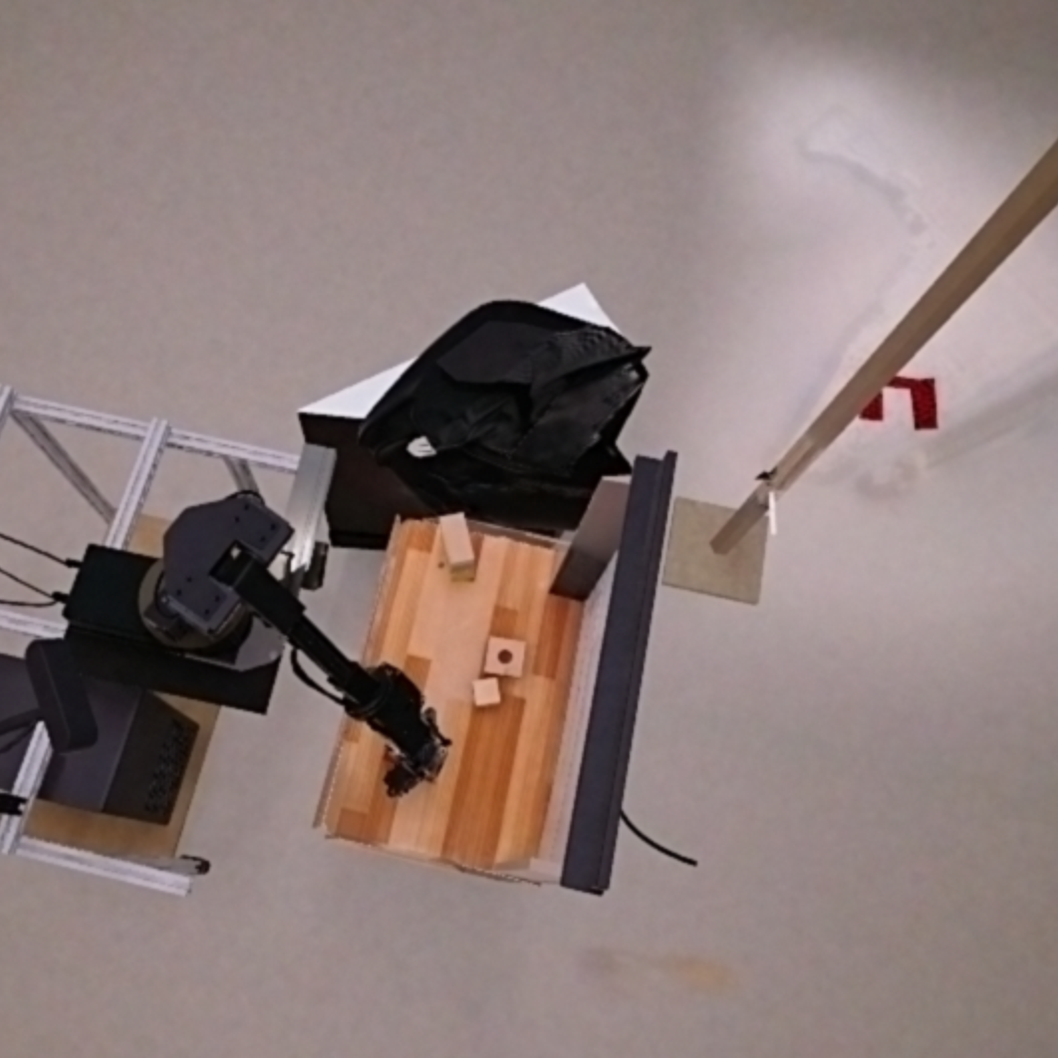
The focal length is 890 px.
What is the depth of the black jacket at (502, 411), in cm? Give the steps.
Actual size ≈ 31.8 cm
Edges: (386, 391), (619, 433)
Apparent size = √((619 − 386)² + (433 − 391)²) = 237 px
Distance = focal length × actual size / apparent size = 890 × 31.8 / 237 = 119.4 cm
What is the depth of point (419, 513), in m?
1.518
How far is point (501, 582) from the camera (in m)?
1.107
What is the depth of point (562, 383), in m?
1.198
